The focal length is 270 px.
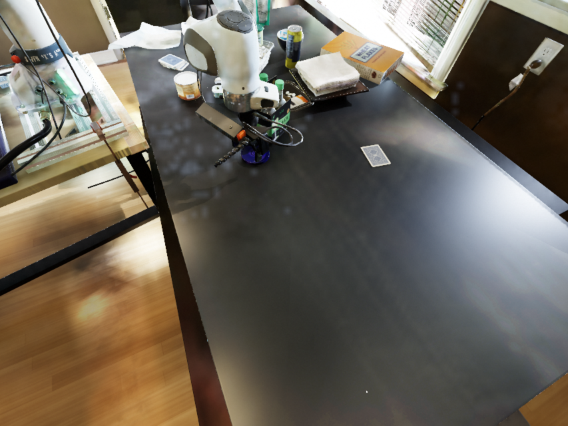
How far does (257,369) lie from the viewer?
1.706 ft

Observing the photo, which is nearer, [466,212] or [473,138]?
[466,212]

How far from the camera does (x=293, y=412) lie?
48.7 cm

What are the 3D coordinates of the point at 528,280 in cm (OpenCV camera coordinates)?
(56.9, 15.8, 65.8)

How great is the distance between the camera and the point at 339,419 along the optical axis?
1.595ft

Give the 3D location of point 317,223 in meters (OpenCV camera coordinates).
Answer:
(0.085, 0.029, 0.712)

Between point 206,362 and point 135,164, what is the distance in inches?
32.39

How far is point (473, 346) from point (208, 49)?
80.7 cm

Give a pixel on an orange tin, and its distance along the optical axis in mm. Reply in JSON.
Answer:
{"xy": [184, 90], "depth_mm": 943}

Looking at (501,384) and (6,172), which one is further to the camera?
(6,172)

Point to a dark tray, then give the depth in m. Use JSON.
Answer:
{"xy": [361, 86], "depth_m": 1.009}

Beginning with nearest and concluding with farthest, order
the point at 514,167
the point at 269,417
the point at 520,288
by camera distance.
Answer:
the point at 269,417 → the point at 520,288 → the point at 514,167

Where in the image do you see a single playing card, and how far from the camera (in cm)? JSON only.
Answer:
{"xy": [372, 156], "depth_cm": 85.9}

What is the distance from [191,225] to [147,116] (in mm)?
488

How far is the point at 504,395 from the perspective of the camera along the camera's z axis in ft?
1.721

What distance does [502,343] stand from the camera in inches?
22.65

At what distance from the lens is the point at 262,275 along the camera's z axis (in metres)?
0.624

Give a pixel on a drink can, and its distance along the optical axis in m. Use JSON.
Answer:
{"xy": [291, 62], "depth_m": 1.095}

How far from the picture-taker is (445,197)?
786 millimetres

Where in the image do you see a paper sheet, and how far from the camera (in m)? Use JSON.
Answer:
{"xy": [148, 39], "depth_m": 1.213}

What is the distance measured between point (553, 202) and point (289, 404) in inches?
52.69

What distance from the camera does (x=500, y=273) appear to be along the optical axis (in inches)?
26.15
